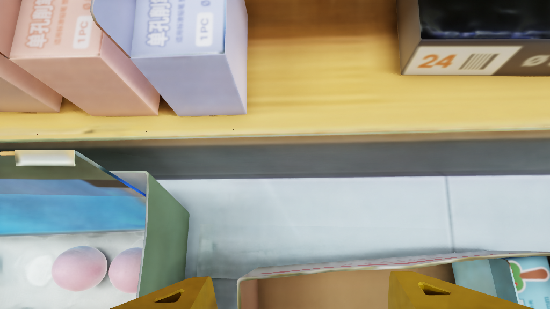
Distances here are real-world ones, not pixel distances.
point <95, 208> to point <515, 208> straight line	30 cm
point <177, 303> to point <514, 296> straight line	19 cm
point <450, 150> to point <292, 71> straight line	11 cm
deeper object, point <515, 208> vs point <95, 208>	point <515, 208>
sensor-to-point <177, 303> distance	7 cm
